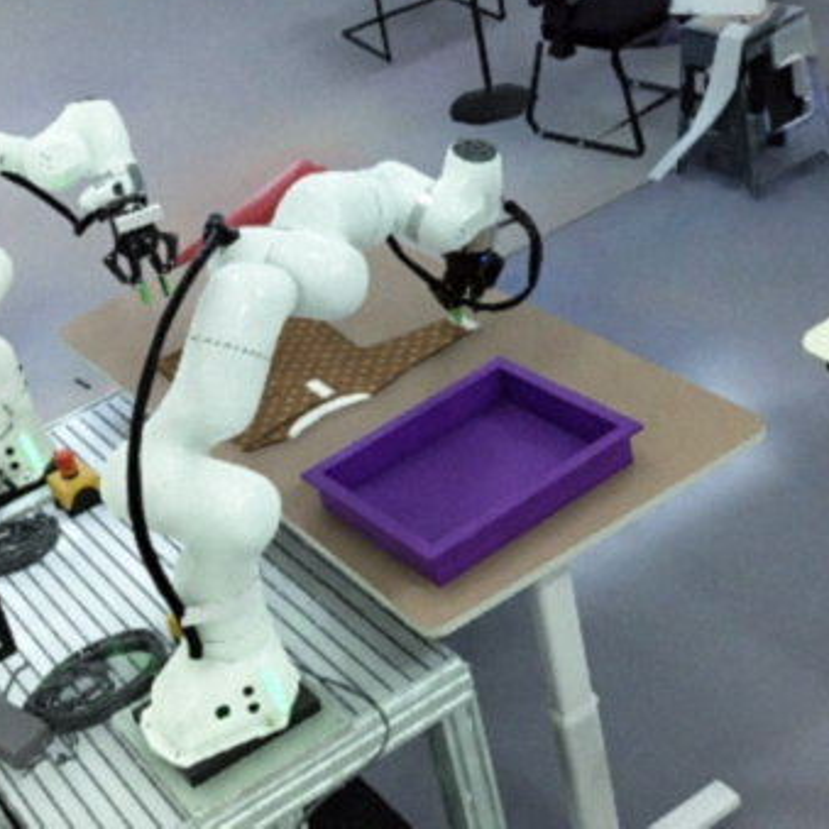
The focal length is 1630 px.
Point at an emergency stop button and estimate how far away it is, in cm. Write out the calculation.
Pixel: (84, 482)
Opposite edges: (56, 452), (85, 510)
Apparent span = √((85 - 56)² + (510 - 452)²) = 65 px
Real span ≈ 11.1 cm
Distance from the camera = focal length × real span / apparent span = 1630 × 11.1 / 65 = 278.4 cm
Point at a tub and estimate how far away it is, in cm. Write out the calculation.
Pixel: (446, 492)
Opposite edges: (362, 535), (590, 398)
Apparent span = √((590 - 362)² + (535 - 398)²) = 266 px
Real span ≈ 38.1 cm
Distance from the camera = focal length × real span / apparent span = 1630 × 38.1 / 266 = 233.5 cm
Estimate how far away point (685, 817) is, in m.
2.76
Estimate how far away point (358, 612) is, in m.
2.35
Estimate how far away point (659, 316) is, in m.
4.18
